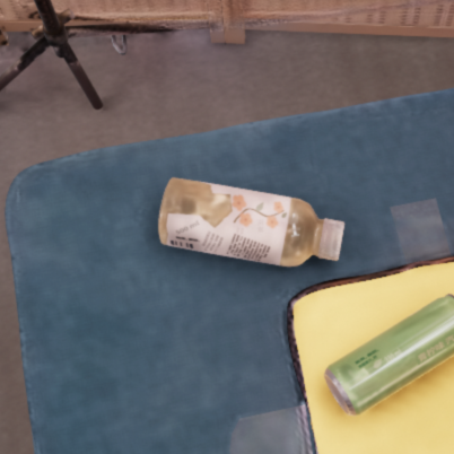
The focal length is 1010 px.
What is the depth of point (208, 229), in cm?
98.0
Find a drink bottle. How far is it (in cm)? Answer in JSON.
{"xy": [295, 224], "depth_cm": 98.3}
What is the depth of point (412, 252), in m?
1.052
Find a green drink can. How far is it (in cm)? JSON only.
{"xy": [412, 357], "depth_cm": 95.7}
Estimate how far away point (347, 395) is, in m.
0.942
